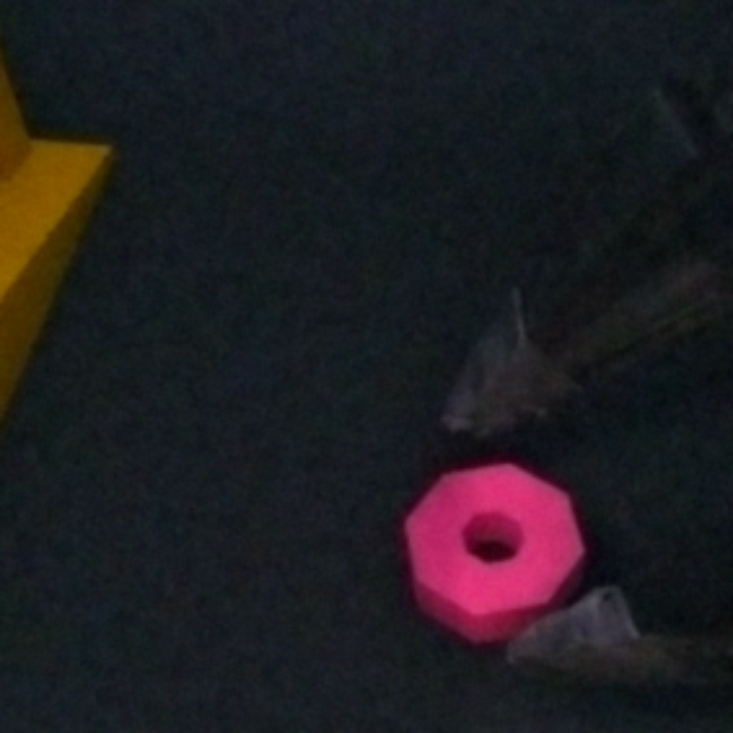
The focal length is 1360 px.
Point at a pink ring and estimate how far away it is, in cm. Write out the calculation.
Position in the image: (444, 550)
Edges: (409, 569), (579, 535)
Size in pixels = sqrt((579 - 409)**2 + (569 - 535)**2) = 173 px
Real size ~ 3.5 cm
Depth = focal length * real size / size in pixels = 1360 * 3.5 / 173 = 27.5 cm
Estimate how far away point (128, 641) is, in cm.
28.1
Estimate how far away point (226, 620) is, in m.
0.28
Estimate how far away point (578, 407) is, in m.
0.31
